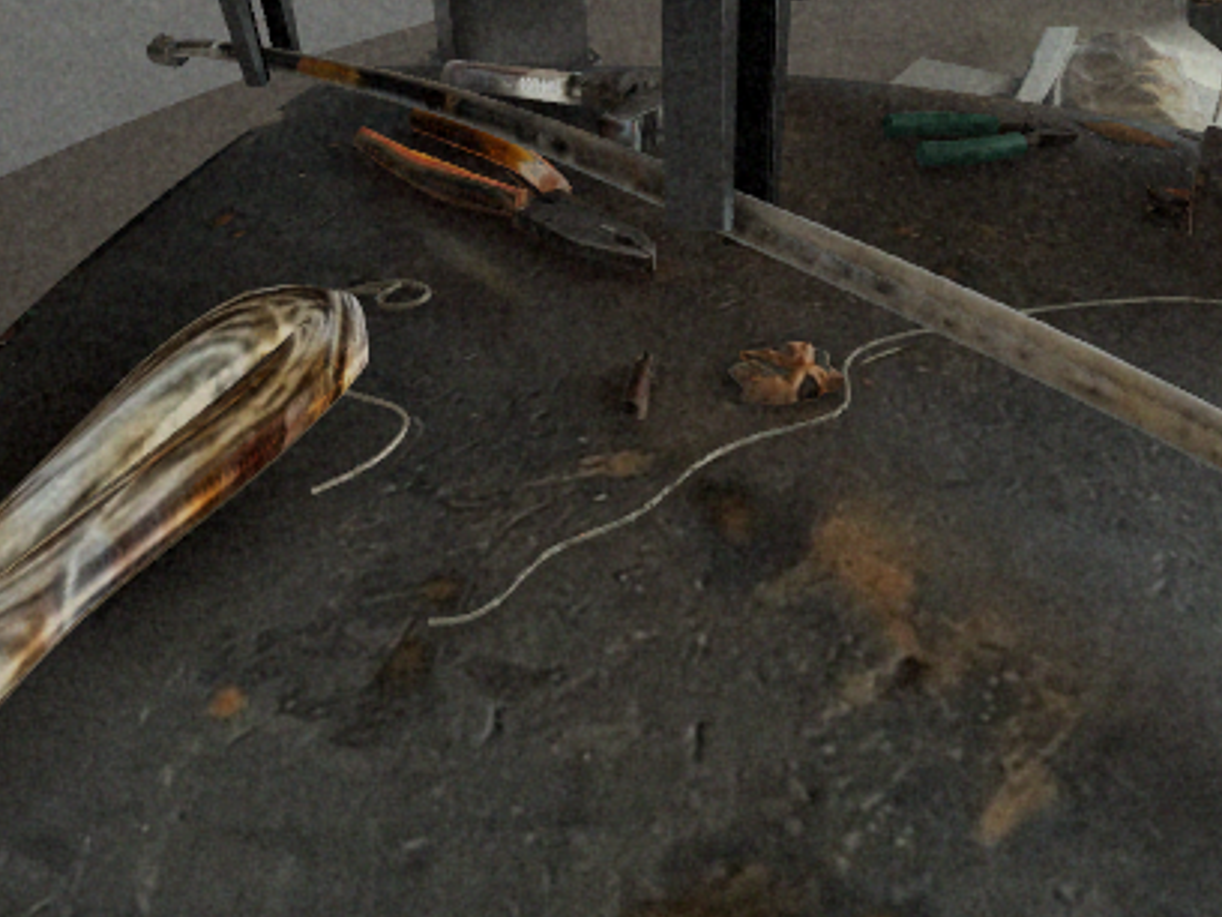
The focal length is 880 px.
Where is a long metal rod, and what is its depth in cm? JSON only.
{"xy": [1154, 409], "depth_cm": 19.9}
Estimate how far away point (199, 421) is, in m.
0.209
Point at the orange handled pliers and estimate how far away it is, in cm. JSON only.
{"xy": [531, 217], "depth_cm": 36.4}
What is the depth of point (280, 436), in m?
0.224
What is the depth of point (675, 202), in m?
0.257
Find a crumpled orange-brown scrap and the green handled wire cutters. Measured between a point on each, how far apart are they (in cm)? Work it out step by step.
Crumpled orange-brown scrap: at (777, 385), depth ≈ 28.6 cm
Green handled wire cutters: at (1025, 136), depth ≈ 45.9 cm
Gap across the image ≈ 20.6 cm
Depth gap = 45.9 − 28.6 = 17.3 cm
Straight-line distance = √(gap across the image² + depth gap²) = √(20.6² + 17.3²) = 26.9 cm
